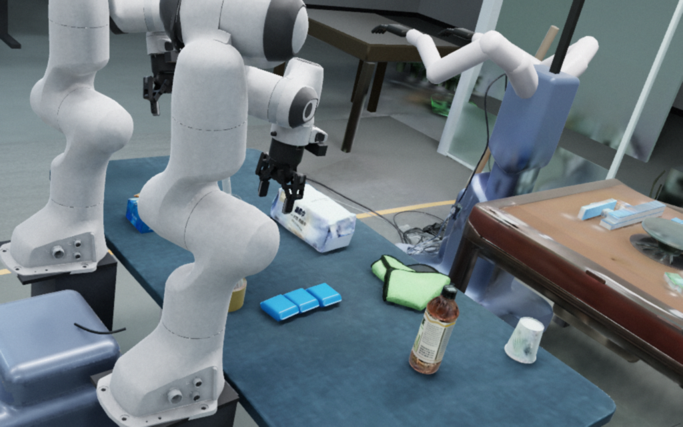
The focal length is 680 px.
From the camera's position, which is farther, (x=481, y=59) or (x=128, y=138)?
(x=481, y=59)

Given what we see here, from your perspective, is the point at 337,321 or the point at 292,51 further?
the point at 337,321

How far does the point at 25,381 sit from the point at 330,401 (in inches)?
21.07

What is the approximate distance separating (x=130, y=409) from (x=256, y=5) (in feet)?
2.240

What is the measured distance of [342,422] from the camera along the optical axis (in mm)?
1235

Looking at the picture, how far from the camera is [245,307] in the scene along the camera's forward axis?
1493 mm

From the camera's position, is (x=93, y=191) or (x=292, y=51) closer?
(x=292, y=51)

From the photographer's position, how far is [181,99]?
37.01 inches

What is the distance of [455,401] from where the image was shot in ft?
4.443

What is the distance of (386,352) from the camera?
145.4 centimetres

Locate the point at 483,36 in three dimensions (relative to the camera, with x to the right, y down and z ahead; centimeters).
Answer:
(49.5, -61.8, 237.1)

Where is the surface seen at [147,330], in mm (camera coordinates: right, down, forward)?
(-725, 436, 2533)

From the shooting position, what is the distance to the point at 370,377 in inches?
53.86

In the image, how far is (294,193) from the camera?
148.8 cm

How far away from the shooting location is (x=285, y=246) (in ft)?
5.835

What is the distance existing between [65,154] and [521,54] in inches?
64.82

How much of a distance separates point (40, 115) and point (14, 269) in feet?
1.075
